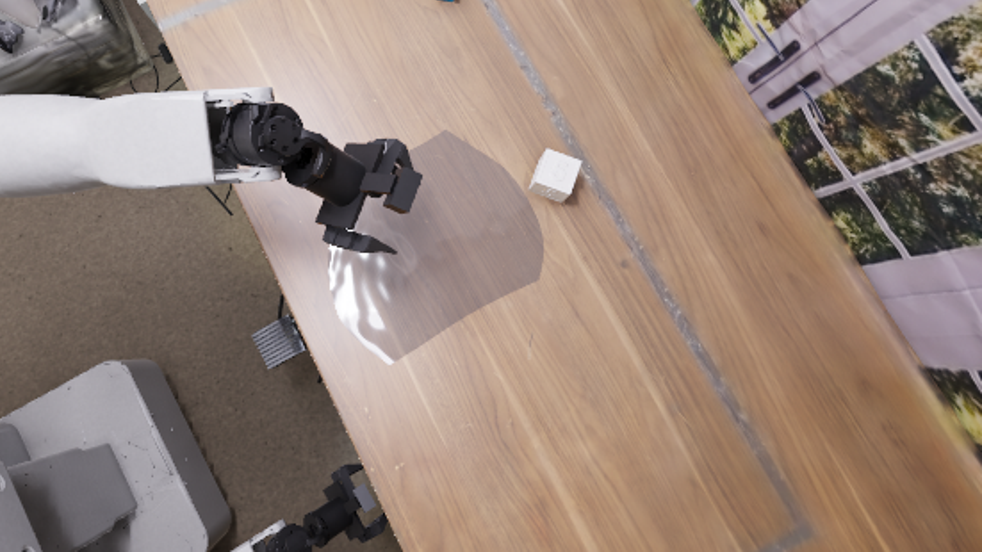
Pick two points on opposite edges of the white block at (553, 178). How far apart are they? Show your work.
Physical span ≈ 6.6 cm
Edge pixels: (547, 197), (563, 154)
Span in pixels = √((563 − 547)² + (197 − 154)²) = 46 px
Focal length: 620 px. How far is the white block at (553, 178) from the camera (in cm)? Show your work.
Depth = focal length × physical span / span in pixels = 620 × 6.6 / 46 = 89.0 cm
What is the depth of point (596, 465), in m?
0.831
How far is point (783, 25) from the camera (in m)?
0.799
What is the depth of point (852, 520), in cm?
82.0
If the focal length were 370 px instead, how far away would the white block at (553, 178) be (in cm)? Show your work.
Depth = focal length × physical span / span in pixels = 370 × 6.6 / 46 = 53.1 cm
